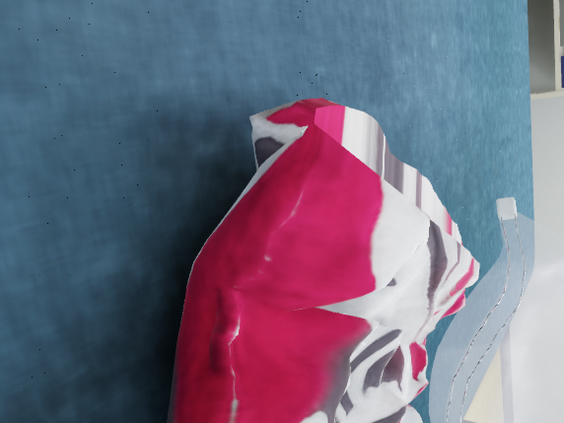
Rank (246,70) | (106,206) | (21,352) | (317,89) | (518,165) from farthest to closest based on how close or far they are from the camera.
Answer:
(518,165), (317,89), (246,70), (106,206), (21,352)

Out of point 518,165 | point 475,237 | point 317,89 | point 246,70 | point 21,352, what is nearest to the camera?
point 21,352

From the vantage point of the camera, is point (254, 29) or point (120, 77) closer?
point (120, 77)

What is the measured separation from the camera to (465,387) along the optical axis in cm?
23.5

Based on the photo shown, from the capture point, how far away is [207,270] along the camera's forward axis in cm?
15.4

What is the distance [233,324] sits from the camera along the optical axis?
0.148 meters

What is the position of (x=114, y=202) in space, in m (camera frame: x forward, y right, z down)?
(0.160, -0.054, -0.003)

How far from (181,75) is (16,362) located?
11.0cm

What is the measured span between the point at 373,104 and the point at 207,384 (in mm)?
225

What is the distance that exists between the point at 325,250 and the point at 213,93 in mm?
85

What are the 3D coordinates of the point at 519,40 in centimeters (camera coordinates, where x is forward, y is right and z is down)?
(72.7, 35.8, -25.8)

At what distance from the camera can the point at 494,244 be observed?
1.962 ft

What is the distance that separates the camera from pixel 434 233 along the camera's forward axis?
0.619ft

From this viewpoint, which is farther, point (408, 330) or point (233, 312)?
point (408, 330)

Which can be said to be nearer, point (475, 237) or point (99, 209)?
point (99, 209)

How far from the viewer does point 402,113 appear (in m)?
0.357

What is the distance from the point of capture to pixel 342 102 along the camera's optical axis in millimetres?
283

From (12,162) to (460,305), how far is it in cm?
22.2

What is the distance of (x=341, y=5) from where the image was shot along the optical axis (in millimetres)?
282

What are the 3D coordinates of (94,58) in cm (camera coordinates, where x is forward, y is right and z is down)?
(15.4, -5.8, -4.8)

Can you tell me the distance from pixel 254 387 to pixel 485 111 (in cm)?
50.9

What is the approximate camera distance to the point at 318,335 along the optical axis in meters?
0.160

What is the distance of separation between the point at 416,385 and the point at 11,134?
0.212 metres
